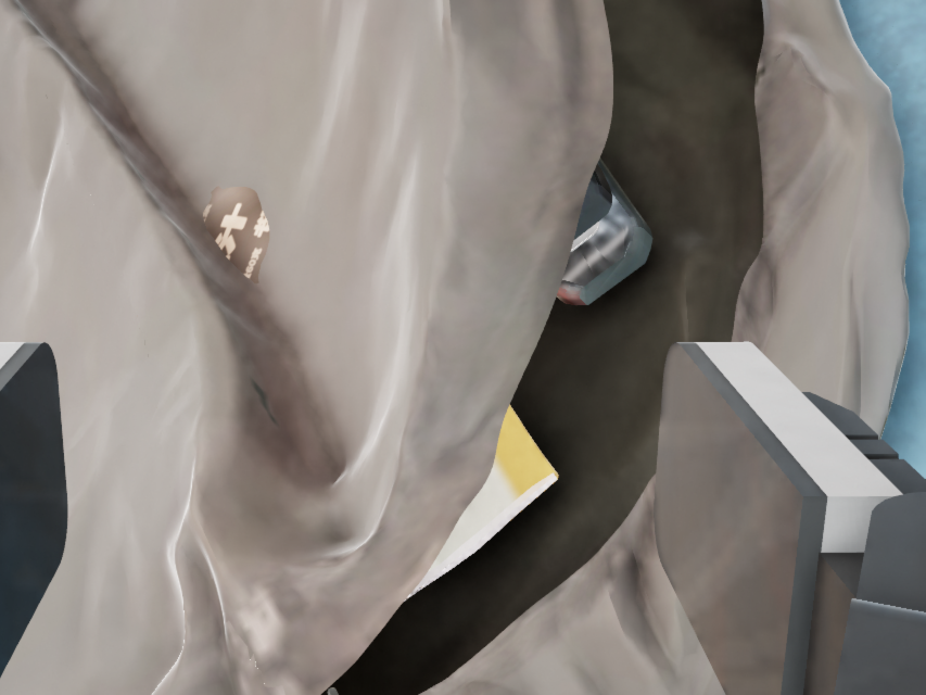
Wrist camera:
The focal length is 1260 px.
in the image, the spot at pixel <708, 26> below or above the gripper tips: above
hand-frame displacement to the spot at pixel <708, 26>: right 91 mm, up 24 mm, forward 238 mm
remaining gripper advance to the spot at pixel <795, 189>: 165 mm
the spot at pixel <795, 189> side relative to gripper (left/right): right
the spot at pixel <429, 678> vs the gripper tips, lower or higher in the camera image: lower
